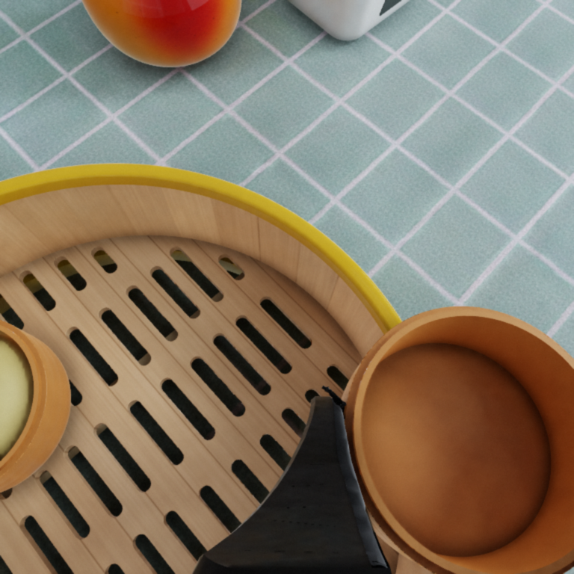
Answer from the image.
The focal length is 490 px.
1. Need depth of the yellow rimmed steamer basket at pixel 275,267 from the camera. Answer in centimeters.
21 centimeters
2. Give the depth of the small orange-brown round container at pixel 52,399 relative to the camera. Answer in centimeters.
17 centimeters
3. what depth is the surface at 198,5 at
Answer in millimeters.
226 millimeters
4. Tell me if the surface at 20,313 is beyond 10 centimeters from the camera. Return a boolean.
true
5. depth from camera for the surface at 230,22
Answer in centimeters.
25 centimeters
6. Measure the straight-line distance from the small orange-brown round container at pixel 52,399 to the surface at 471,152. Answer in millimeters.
227 millimeters
